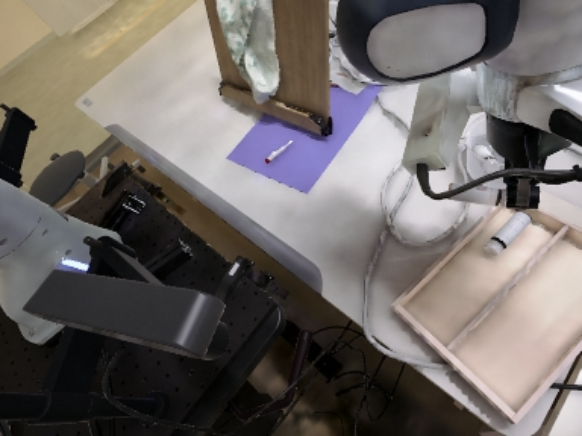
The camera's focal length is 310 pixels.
depth of the small bottle @ <503, 241> (millimetres) = 427
range to the towel @ <246, 20> (millimetres) = 657
range to the purple sheet @ <284, 167> (millimetres) = 694
the light wooden divided tray @ <552, 317> camera range (millimetres) = 378
